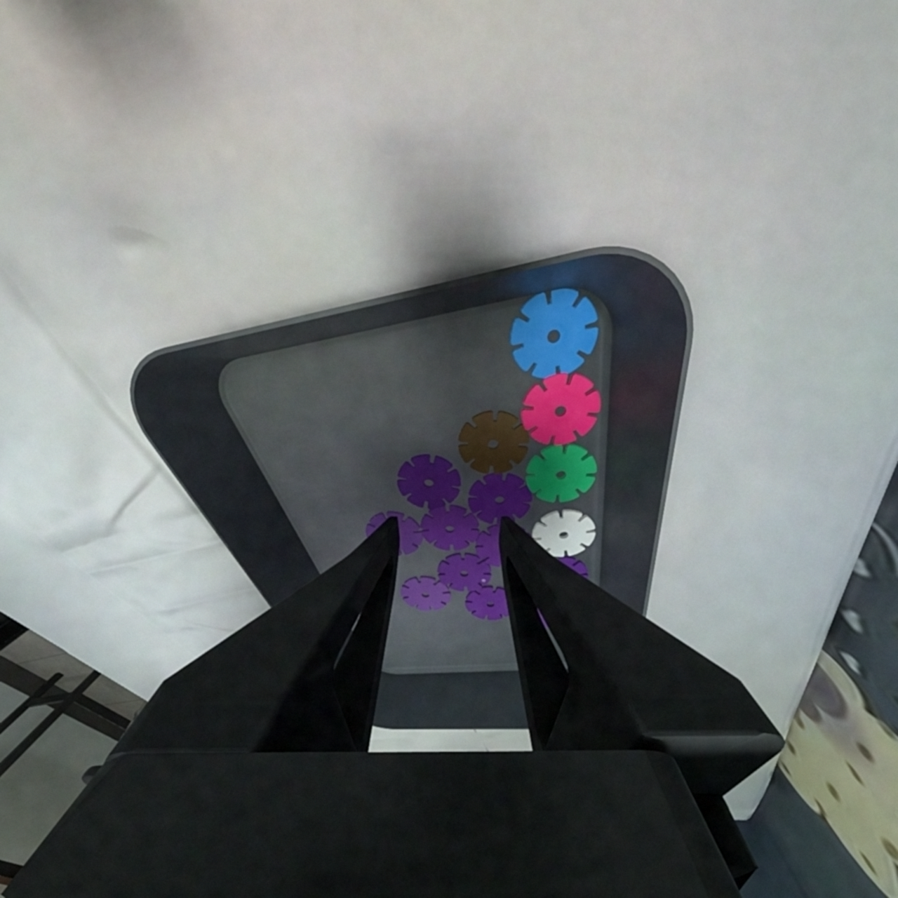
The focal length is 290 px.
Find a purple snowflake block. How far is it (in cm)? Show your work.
Pixel: (495, 485)
Edges: (468, 498), (532, 498)
Size in the image = 532 − 468 = 64 px
True size ≈ 3.3 cm
Depth = focal length × true size / size in the image = 290 × 3.3 / 64 = 15.0 cm
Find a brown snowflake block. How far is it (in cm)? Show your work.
Pixel: (506, 450)
Edges: (465, 442), (528, 442)
Size in the image = 528 − 465 = 63 px
True size ≈ 2.9 cm
Depth = focal length × true size / size in the image = 290 × 2.9 / 63 = 13.3 cm
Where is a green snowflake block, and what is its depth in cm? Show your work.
Pixel: (555, 464)
Edges: (526, 476), (596, 469)
Size in the image = √((596 − 526)² + (476 − 469)²) = 70 px
True size ≈ 3.3 cm
Depth = focal length × true size / size in the image = 290 × 3.3 / 70 = 13.7 cm
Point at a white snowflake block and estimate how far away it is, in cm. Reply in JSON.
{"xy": [569, 523], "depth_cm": 15.2}
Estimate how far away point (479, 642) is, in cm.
21.1
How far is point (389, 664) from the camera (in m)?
0.23
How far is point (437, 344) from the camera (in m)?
0.12
